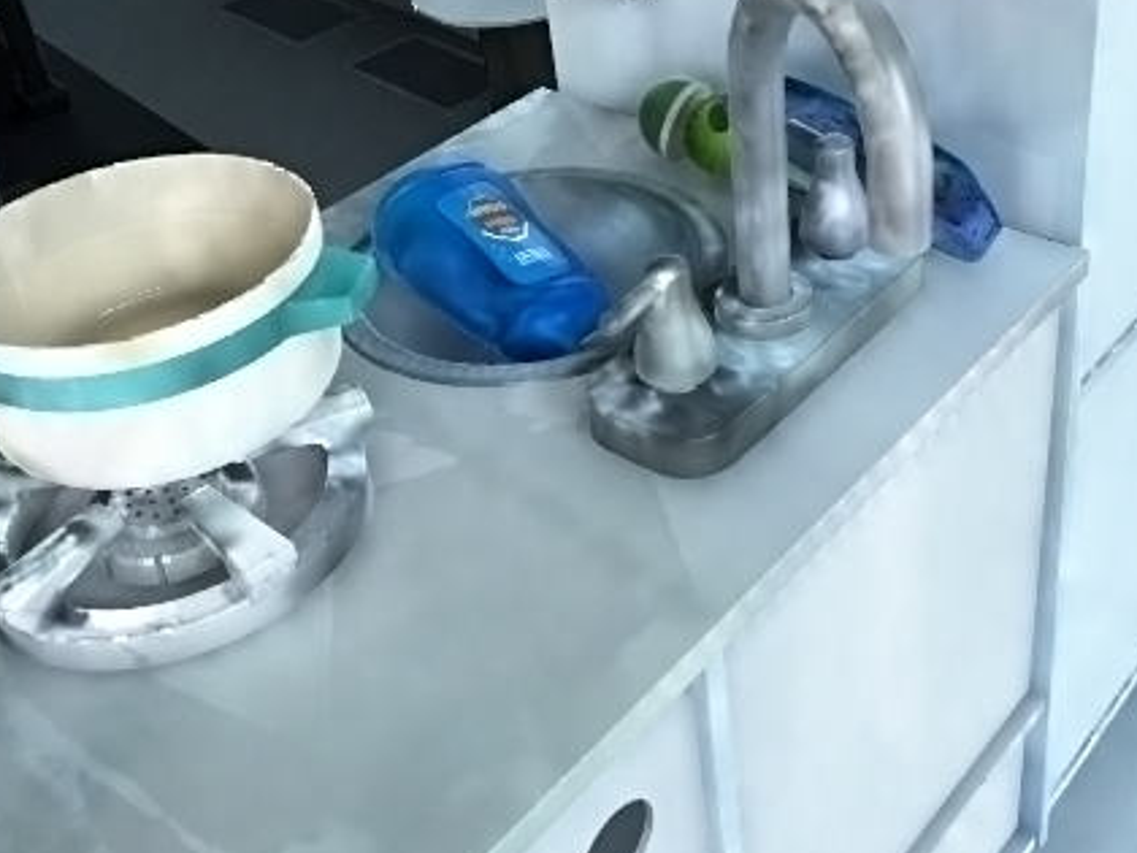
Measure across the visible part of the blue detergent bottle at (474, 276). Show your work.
Actual span ~ 5.9 cm
Endpoints: (438, 313), (535, 216)
Span in the image = sqrt((535 - 438)**2 + (313 - 216)**2) = 137 px
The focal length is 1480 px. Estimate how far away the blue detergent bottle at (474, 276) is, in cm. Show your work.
Distance = focal length * actual span / span in the image = 1480 * 5.9 / 137 = 63.7 cm
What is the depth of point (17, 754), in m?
0.420
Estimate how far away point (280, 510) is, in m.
0.499
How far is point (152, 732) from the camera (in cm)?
42.3
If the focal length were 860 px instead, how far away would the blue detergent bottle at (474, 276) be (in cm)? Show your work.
Distance = focal length * actual span / span in the image = 860 * 5.9 / 137 = 37.0 cm
